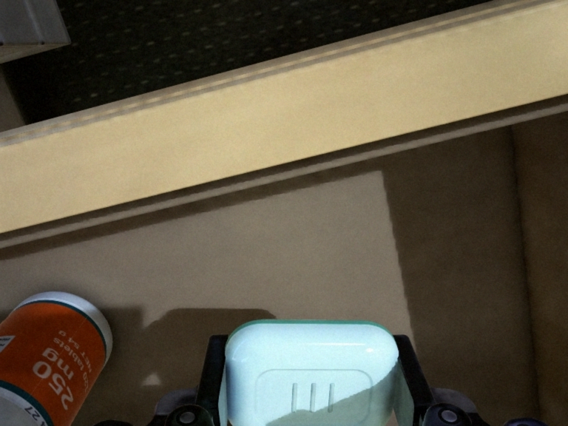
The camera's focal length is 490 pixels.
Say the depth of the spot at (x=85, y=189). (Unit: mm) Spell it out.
One hundred seven millimetres.
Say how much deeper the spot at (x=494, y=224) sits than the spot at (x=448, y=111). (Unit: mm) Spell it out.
One hundred twenty-seven millimetres.
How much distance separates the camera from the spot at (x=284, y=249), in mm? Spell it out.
Two hundred thirty-one millimetres.
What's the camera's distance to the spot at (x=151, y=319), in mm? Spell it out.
Two hundred forty-four millimetres.
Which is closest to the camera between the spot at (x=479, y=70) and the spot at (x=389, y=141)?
The spot at (x=479, y=70).
